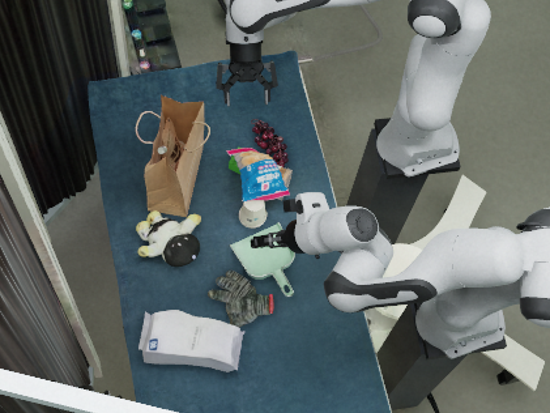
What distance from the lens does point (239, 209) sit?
94.49 inches

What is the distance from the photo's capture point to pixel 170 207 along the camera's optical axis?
2.349m

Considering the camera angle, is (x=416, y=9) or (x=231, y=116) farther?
(x=231, y=116)

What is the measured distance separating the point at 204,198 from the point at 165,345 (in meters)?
0.442

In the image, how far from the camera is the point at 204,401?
2.192 m

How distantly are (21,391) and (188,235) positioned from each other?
1.181 m

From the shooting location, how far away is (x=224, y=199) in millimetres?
2409

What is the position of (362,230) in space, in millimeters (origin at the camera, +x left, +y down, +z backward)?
(-172, 47, -1805)

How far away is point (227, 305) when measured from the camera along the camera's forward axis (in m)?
2.282

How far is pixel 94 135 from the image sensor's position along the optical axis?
8.073ft

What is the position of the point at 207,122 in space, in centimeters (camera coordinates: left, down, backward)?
(18.3, -22.8, -249.9)

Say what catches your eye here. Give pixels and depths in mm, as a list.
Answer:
- dark red grapes (277,145): 2447 mm
- brown paper bag (166,191): 2284 mm
- white tissue pack (207,339): 2147 mm
- grey knitted glove (237,301): 2282 mm
- blue snack bag (250,160): 2331 mm

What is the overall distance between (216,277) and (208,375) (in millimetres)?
250

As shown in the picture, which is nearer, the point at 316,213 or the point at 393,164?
the point at 316,213

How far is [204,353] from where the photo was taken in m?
2.136

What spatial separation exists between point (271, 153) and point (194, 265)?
0.371m

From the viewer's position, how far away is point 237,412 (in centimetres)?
218.7

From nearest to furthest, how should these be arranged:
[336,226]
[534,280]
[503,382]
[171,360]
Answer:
[534,280]
[336,226]
[171,360]
[503,382]
